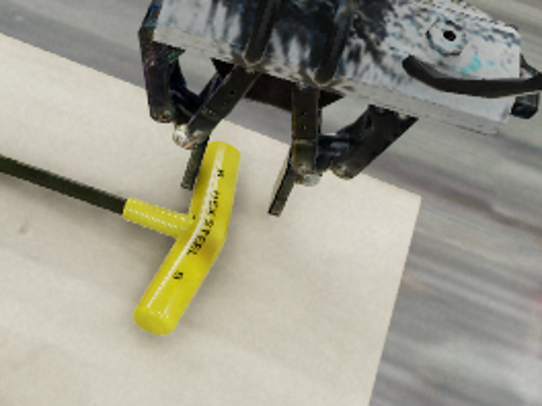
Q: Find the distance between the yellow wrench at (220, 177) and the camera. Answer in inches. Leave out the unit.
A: 21.7
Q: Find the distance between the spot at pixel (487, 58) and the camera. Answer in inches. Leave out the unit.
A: 14.8
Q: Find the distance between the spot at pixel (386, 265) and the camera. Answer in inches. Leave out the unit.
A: 22.3
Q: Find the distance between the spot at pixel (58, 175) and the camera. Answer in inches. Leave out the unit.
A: 21.0
